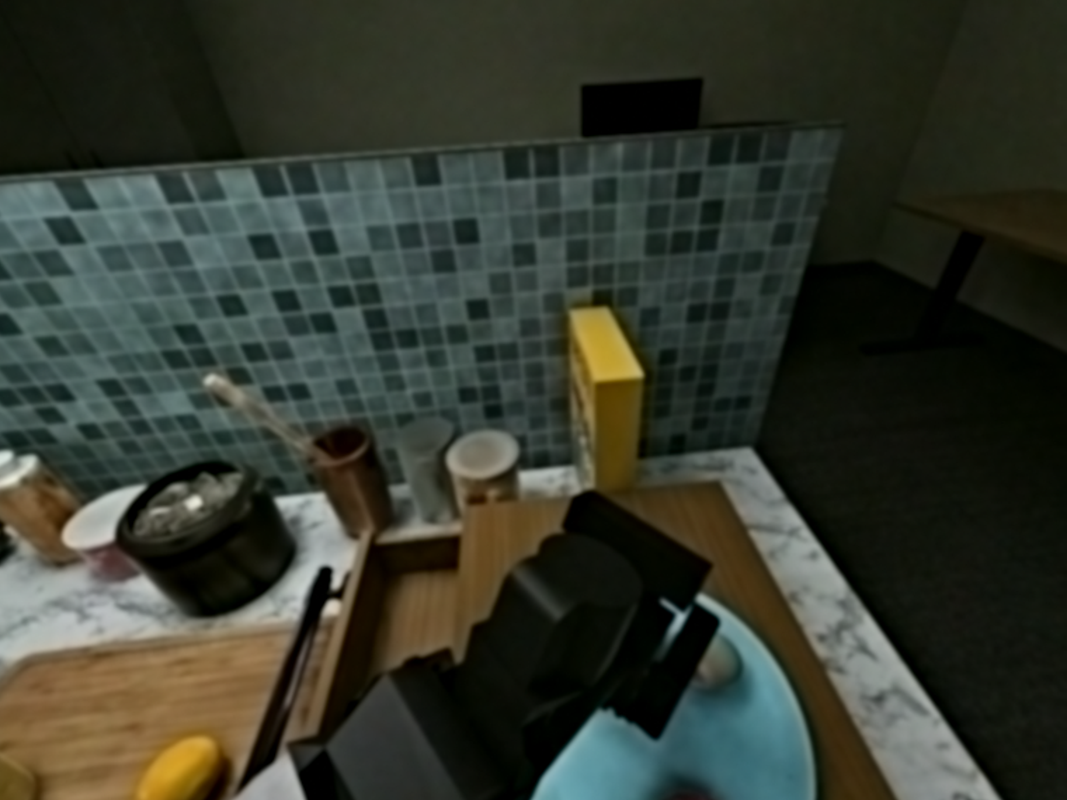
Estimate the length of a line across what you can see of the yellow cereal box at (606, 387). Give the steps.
Real size ≈ 25.3 cm
Opposite edges: (604, 307), (609, 491)
Size in the image = √((609 - 604)² + (491 - 307)²) = 184 px
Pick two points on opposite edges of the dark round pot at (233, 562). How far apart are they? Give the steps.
Real size ≈ 21.0 cm
Opposite edges: (166, 474), (245, 606)
Size in the image = √((245 - 166)² + (606 - 474)²) = 154 px
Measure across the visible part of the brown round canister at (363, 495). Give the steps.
Real size ≈ 17.7 cm
Opposite edges: (329, 428), (382, 533)
Size in the image = √((382 - 329)² + (533 - 428)²) = 118 px
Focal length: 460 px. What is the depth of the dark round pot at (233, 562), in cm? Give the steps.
Distance from the camera = focal length · real size / size in the image = 460 · 21.0 / 154 = 62.7 cm
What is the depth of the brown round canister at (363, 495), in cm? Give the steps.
Distance from the camera = focal length · real size / size in the image = 460 · 17.7 / 118 = 69.0 cm
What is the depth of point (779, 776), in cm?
34.9
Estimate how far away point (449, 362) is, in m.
0.690
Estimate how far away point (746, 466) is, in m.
0.794
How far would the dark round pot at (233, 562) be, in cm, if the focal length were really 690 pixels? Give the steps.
Distance from the camera = focal length · real size / size in the image = 690 · 21.0 / 154 = 94.1 cm
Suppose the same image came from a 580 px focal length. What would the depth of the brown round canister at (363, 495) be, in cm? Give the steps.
Distance from the camera = focal length · real size / size in the image = 580 · 17.7 / 118 = 87.0 cm
